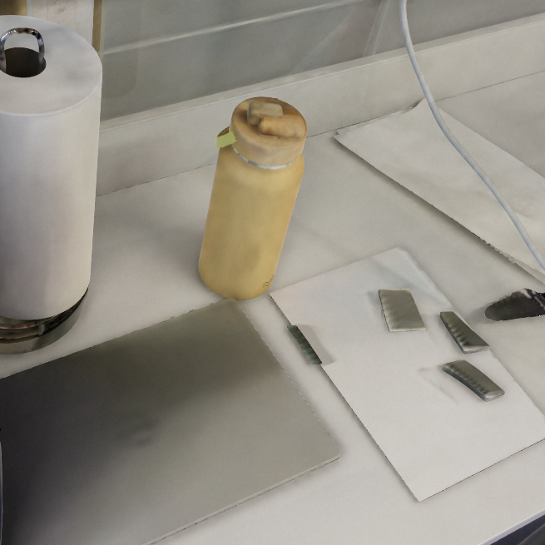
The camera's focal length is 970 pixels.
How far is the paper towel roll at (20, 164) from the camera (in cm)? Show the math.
Actual size ≈ 30.3 cm
Edges: (20, 14), (20, 319)
Size in pixels = 319 − 14 = 305 px
Distance from the camera = focal length × actual size ÷ size in pixels = 970 × 30.3 ÷ 305 = 96.4 cm
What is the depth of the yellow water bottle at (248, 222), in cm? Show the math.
Actual size ≈ 9.0 cm
Edges: (207, 215), (286, 230)
Size in pixels = √((286 − 207)² + (230 − 215)²) = 80 px
Distance from the camera = focal length × actual size ÷ size in pixels = 970 × 9.0 ÷ 80 = 109.1 cm
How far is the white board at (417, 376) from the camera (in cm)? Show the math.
Actual size ≈ 30.0 cm
Edges: (334, 269), (488, 467)
Size in pixels = √((488 − 334)² + (467 − 269)²) = 251 px
Distance from the camera = focal length × actual size ÷ size in pixels = 970 × 30.0 ÷ 251 = 115.9 cm
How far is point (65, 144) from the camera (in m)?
0.833
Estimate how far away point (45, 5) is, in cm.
95.8
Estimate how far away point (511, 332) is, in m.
1.177
